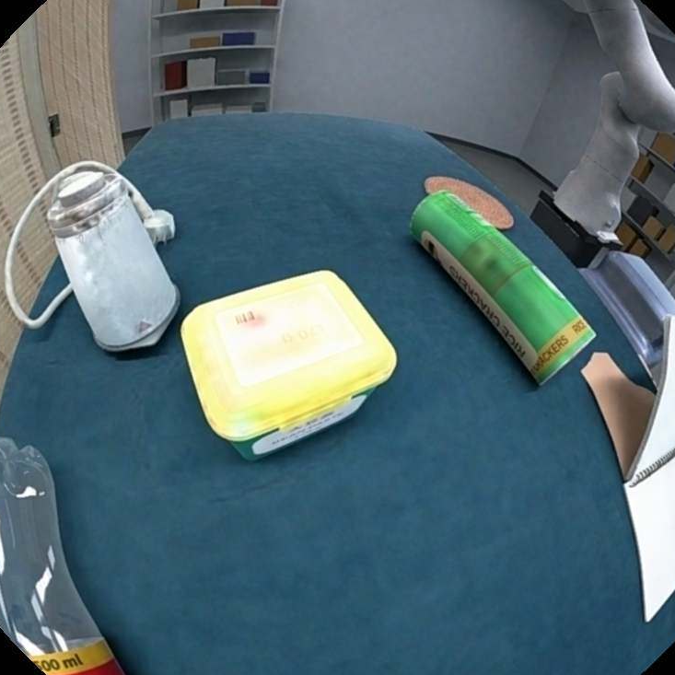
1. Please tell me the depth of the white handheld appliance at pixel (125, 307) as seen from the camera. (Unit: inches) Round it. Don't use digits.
six inches
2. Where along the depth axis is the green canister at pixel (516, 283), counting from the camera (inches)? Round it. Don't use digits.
eight inches
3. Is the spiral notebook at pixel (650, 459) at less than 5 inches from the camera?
no
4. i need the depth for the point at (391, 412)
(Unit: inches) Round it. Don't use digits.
eight inches
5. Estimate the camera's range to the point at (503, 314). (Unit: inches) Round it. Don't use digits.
nine inches
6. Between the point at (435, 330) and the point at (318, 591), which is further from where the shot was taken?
the point at (435, 330)
